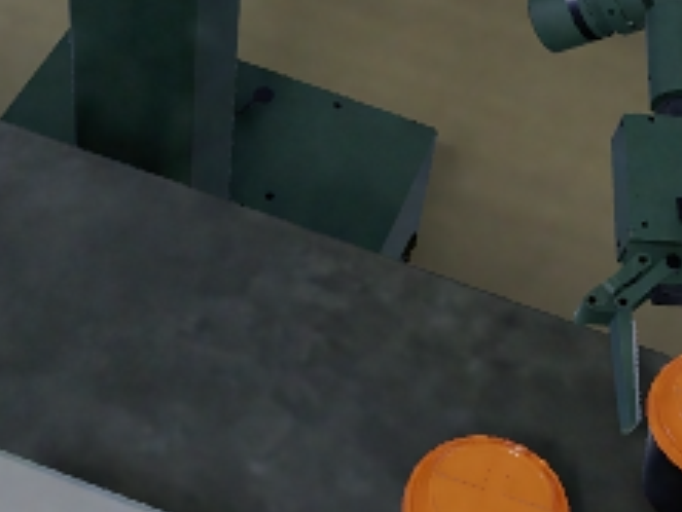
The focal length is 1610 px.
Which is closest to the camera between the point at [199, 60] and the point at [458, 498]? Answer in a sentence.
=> The point at [458, 498] sits closer.
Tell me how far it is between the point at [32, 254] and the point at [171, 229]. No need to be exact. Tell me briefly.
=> Around 9 centimetres, point to point.
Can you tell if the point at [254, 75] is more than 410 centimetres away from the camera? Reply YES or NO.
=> NO
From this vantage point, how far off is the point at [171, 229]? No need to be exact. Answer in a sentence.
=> The depth is 111 centimetres.
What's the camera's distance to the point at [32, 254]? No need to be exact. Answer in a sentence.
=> It's about 108 centimetres away.
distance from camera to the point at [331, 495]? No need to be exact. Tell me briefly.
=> 99 centimetres.
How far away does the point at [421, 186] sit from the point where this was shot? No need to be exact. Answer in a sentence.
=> It's 225 centimetres away.
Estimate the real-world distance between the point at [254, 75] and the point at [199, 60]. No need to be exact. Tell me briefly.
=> Close to 54 centimetres.
